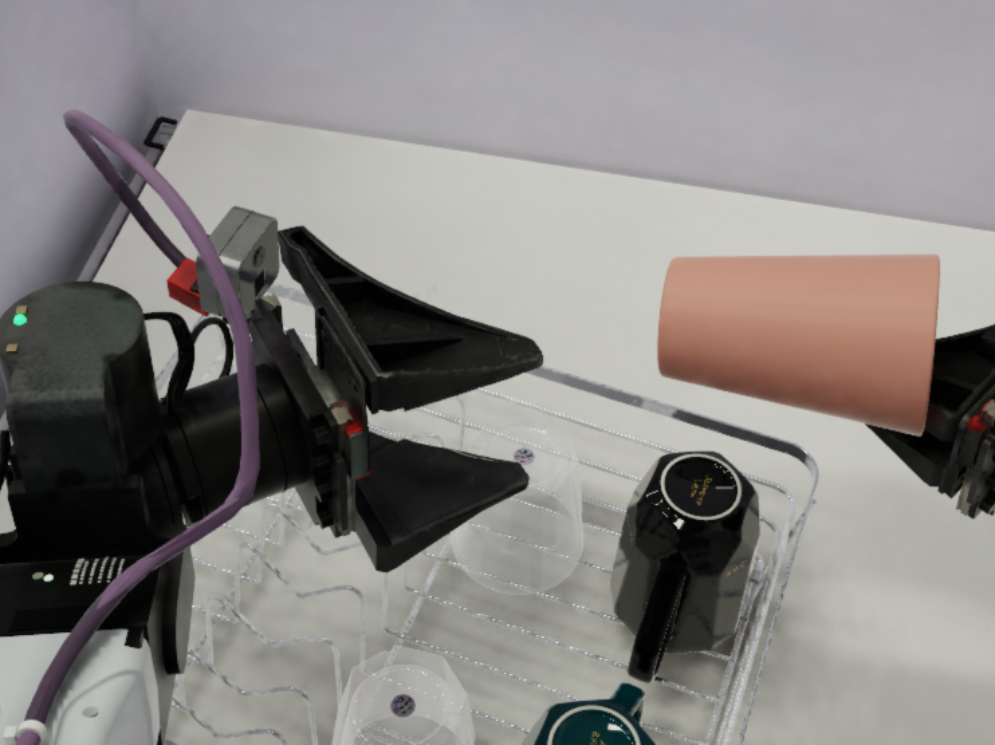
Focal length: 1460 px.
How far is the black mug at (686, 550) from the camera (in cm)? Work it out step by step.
True span ≈ 12.9 cm
Endpoints: (662, 660), (709, 450)
Span in pixels = sqrt((709 - 662)^2 + (660 - 450)^2) = 215 px
Depth = focal length * true span / span in pixels = 1460 * 12.9 / 215 = 87.6 cm
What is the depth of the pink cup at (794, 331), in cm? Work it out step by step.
True span ≈ 12.8 cm
Endpoints: (659, 318), (934, 346)
Span in pixels = sqrt((934 - 659)^2 + (346 - 318)^2) = 276 px
Depth = focal length * true span / span in pixels = 1460 * 12.8 / 276 = 67.7 cm
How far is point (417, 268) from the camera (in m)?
1.14
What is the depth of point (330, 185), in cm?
120.9
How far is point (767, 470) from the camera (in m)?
1.01
